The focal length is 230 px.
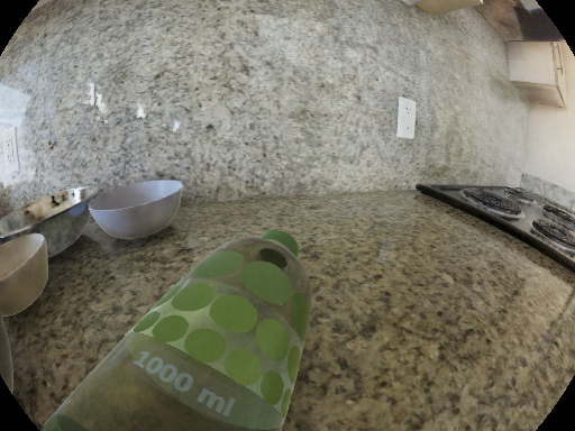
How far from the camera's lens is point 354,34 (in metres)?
0.399

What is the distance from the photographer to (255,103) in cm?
41.2

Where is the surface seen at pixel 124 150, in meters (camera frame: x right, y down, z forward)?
(-0.332, -0.131, 0.364)

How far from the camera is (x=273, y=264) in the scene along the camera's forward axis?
4.78 inches

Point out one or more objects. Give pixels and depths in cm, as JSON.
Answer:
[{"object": "white bowl", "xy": [128, 219], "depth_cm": 24.9}]

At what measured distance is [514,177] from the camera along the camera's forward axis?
864 mm

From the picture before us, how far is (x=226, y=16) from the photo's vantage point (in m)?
0.320

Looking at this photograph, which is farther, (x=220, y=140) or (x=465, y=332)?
(x=220, y=140)

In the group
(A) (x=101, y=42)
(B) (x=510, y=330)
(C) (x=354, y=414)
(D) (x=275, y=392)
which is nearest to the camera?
(D) (x=275, y=392)

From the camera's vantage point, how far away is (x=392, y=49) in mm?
434

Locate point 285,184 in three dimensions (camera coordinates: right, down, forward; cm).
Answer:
(-0.4, -6.8, 49.5)

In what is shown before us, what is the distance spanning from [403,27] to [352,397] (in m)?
0.759

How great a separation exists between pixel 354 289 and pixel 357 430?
14.3 cm

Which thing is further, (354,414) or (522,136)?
(522,136)

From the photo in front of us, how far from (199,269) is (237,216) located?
291mm

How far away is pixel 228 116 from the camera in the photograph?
1.335ft

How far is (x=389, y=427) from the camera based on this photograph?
0.084 meters

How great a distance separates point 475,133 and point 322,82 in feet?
2.229
